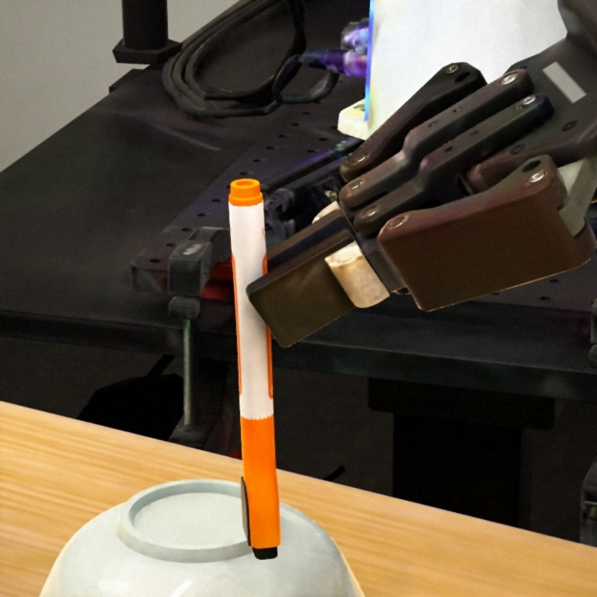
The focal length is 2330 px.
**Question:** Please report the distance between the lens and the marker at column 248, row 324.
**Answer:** 0.71 m

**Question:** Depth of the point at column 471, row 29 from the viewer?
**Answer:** 1.19 m

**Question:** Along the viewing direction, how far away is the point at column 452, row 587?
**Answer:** 0.89 m

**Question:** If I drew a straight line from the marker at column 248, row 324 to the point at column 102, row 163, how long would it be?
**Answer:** 0.70 m

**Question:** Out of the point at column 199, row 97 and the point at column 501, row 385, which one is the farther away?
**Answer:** the point at column 199, row 97

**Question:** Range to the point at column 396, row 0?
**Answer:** 1.23 m

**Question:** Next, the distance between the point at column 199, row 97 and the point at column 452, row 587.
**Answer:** 0.66 m

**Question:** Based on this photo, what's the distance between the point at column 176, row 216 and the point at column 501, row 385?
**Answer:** 0.27 m

